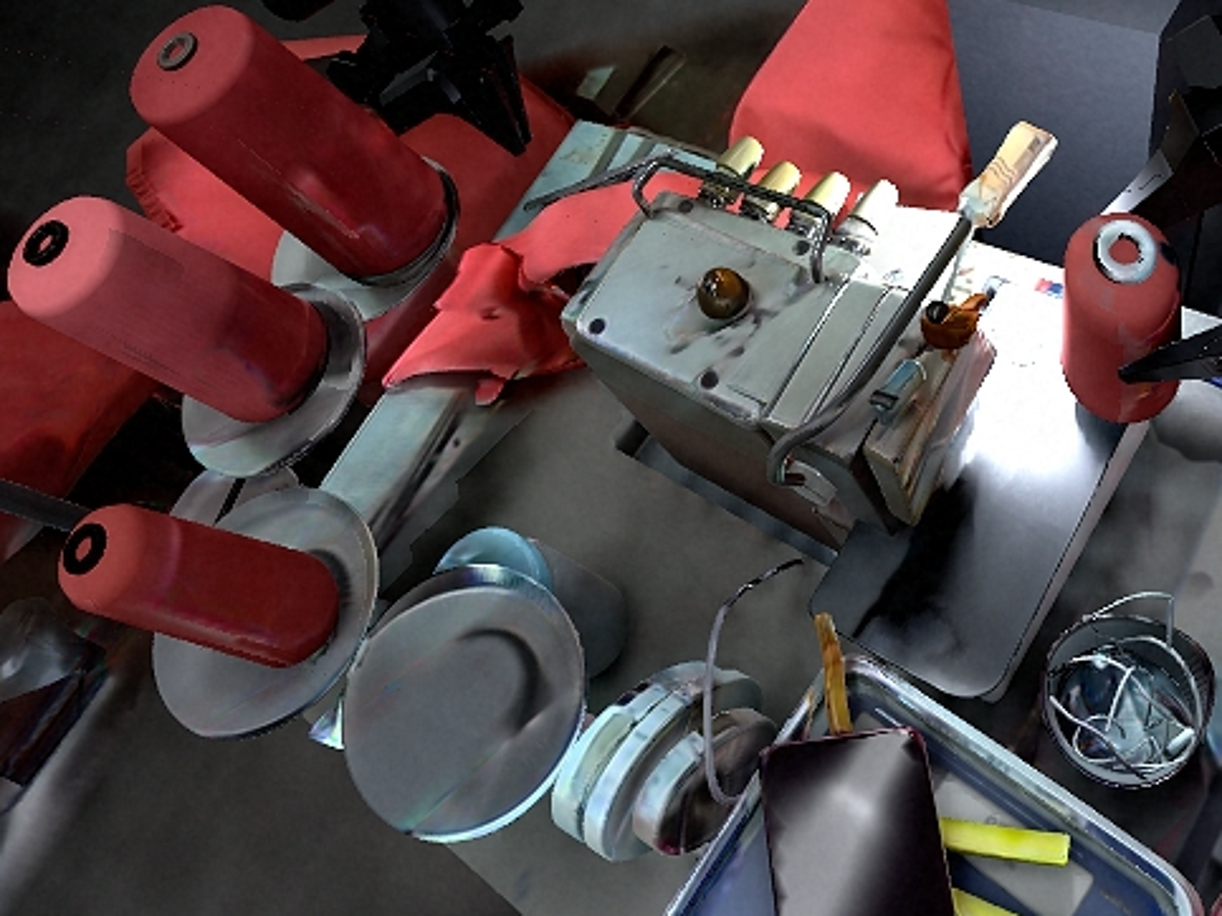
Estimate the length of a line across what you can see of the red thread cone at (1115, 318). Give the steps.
Physical size ≈ 4.9 cm
Edge pixels: (1062, 318), (1181, 318)
Size in pixels = 1181 - 1062 = 119 px
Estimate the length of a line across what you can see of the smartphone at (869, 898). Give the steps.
Physical size ≈ 7.7 cm
Edge pixels: (774, 912), (951, 887)
Size in pixels = sqrt((951 - 774)^2 + (912 - 887)^2) = 179 px
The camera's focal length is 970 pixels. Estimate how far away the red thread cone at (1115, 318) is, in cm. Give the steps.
Distance from the camera = focal length * physical size / size in pixels = 970 * 4.9 / 119 = 39.9 cm
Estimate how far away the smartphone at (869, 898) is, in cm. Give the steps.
Distance from the camera = focal length * physical size / size in pixels = 970 * 7.7 / 179 = 41.7 cm
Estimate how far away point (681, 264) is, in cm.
48.7
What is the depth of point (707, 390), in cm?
45.5
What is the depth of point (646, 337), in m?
0.476
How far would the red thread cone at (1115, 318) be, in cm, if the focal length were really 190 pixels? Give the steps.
Distance from the camera = focal length * physical size / size in pixels = 190 * 4.9 / 119 = 7.8 cm
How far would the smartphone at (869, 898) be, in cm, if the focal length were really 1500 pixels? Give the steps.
Distance from the camera = focal length * physical size / size in pixels = 1500 * 7.7 / 179 = 64.5 cm
